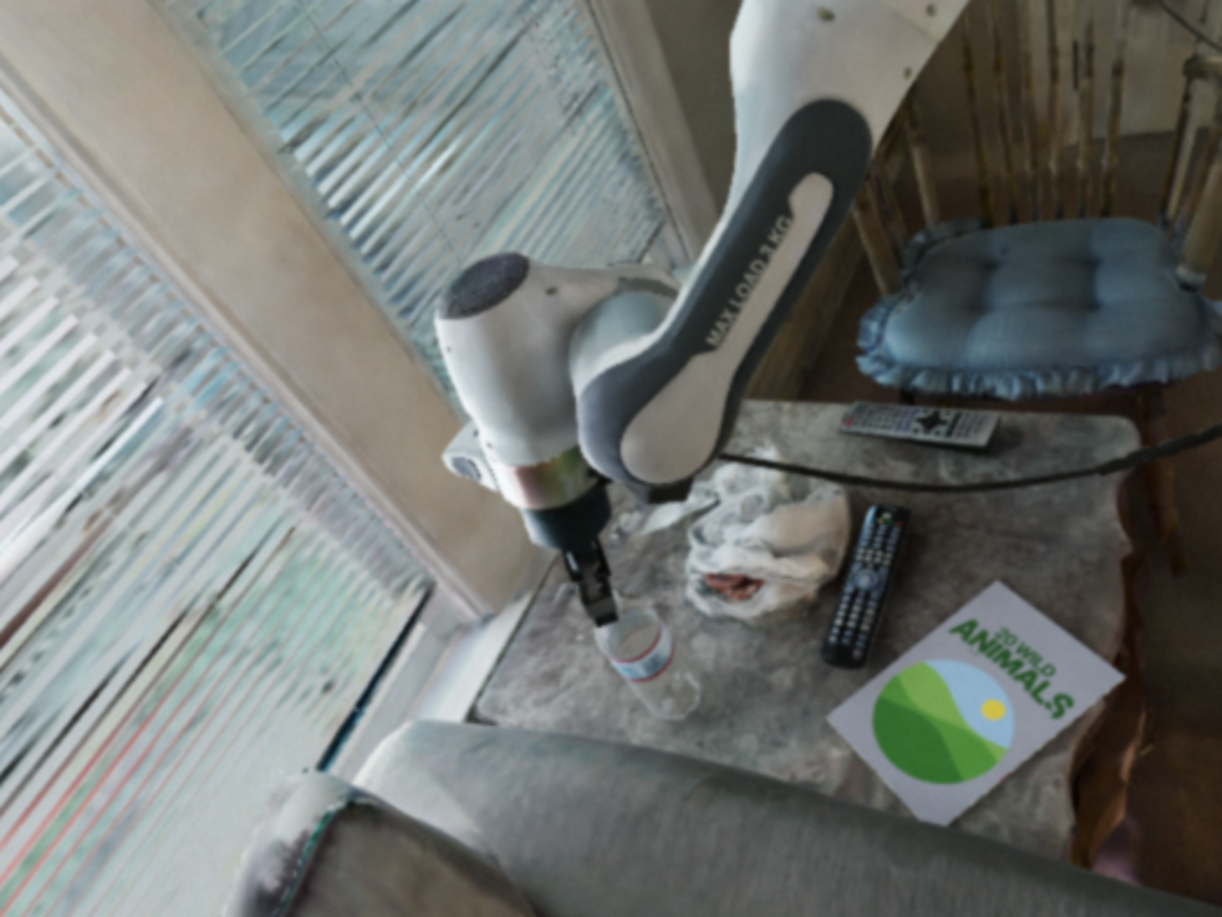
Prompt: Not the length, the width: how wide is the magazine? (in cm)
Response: approximately 15.1 centimetres

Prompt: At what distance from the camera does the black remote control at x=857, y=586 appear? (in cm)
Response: approximately 93.8 centimetres

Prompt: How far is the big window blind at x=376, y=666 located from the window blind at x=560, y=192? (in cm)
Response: approximately 68.5 centimetres

